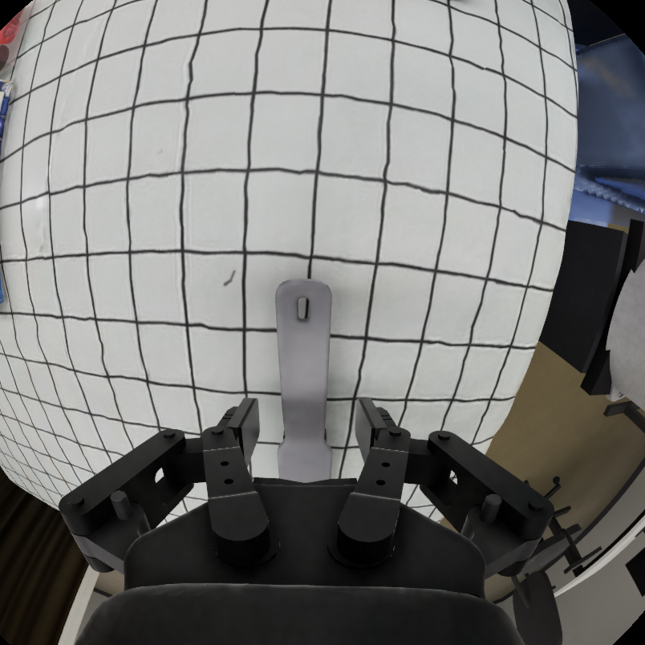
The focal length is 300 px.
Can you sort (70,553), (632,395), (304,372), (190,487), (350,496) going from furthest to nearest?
(70,553)
(632,395)
(304,372)
(190,487)
(350,496)

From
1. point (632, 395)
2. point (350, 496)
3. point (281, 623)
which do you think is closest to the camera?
point (281, 623)

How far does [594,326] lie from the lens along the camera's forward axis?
0.200 meters

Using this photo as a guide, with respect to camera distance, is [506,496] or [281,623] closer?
[281,623]

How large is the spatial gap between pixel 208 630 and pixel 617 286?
33.2 centimetres

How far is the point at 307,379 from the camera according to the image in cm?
14.7

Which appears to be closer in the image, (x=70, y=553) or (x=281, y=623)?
(x=281, y=623)

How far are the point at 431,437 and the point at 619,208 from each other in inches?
17.76

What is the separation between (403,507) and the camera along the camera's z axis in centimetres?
6.6

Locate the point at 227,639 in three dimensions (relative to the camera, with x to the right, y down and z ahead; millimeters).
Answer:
(-8, 27, 14)

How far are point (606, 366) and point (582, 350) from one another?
0.031 m

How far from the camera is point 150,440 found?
0.091 metres

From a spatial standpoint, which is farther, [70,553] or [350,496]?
[70,553]

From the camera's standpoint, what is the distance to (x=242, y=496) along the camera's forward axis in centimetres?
5.8

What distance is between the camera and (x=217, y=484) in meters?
0.065

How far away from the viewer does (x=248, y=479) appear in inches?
2.72

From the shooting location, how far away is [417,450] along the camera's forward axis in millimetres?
102

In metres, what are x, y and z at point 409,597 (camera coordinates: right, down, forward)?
(0.010, 0.029, 0.021)

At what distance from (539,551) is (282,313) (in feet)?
6.474

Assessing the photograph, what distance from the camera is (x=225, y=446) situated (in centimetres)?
9.4

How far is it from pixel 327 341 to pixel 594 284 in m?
0.269

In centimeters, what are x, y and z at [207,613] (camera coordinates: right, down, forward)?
(-1.1, 2.7, 1.7)
